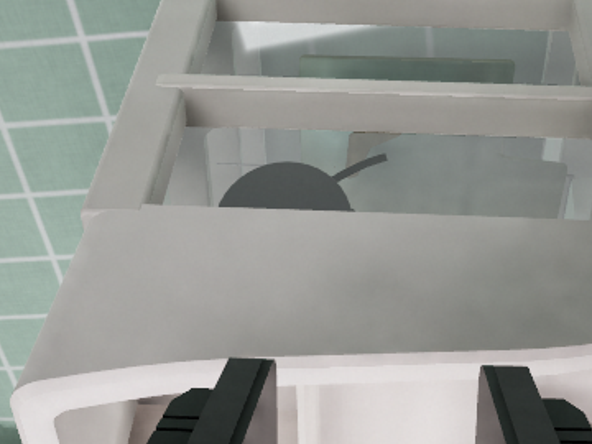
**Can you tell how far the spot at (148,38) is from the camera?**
Measured from the camera, the spot at (148,38) is 12.5 in away.

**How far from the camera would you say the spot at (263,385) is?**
Relative to the camera, the spot at (263,385) sits at a depth of 5.6 in.

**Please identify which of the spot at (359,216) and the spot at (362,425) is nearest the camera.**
When the spot at (359,216) and the spot at (362,425) are compared by distance to the camera, the closer is the spot at (359,216).

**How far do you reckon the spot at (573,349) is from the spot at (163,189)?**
Taking depth into account, the spot at (573,349) and the spot at (163,189) are 4.5 in apart.

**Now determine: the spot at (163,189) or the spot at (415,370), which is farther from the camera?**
Between the spot at (415,370) and the spot at (163,189), the one that lies farther from the camera is the spot at (163,189).

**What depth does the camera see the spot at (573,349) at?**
The camera is separated from the spot at (573,349) by 8.4 in.

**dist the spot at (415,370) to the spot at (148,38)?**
Taking depth into account, the spot at (415,370) and the spot at (148,38) are 5.9 in apart.

